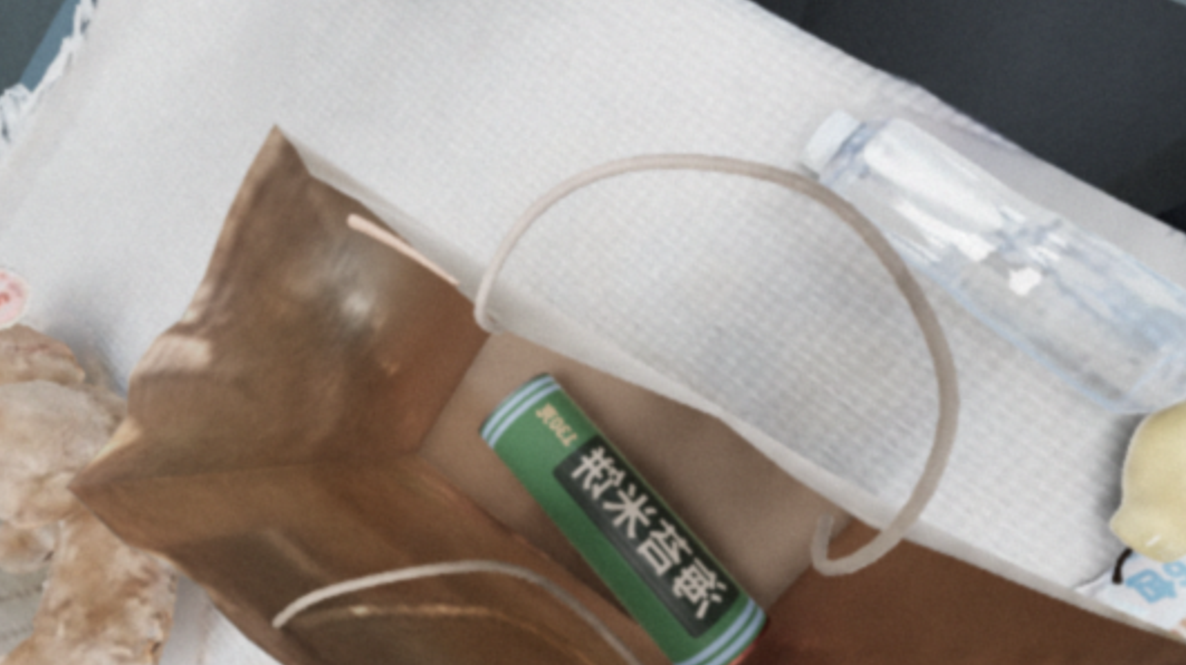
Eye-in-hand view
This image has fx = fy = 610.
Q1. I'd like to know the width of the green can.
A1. 61 mm

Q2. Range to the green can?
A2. 359 mm

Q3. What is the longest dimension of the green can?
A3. 205 mm

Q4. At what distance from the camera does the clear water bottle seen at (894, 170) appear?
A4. 344 mm

